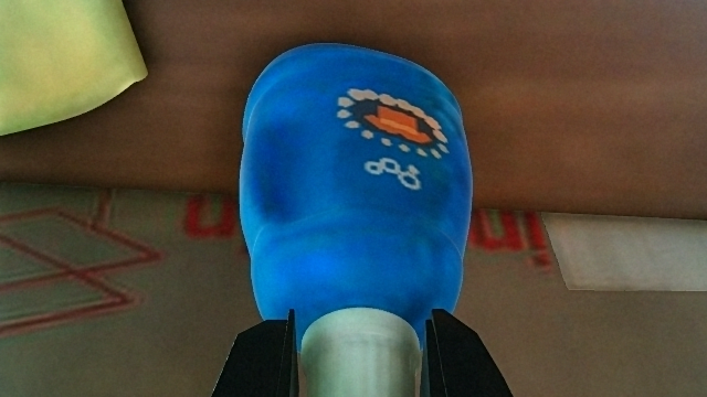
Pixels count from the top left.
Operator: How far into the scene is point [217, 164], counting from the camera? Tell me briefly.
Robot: About 10.0 inches.
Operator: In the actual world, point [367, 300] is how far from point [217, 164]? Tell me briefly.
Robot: Straight line: 5.6 inches.
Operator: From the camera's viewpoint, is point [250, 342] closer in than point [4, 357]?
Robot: Yes
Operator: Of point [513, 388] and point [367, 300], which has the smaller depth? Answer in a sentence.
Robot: That's point [367, 300].
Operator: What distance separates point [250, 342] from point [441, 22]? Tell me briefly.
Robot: roughly 5.5 inches
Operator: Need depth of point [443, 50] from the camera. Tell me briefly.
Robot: Depth: 8.7 inches.
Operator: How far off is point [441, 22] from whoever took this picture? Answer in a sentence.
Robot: It's about 8.4 inches away.
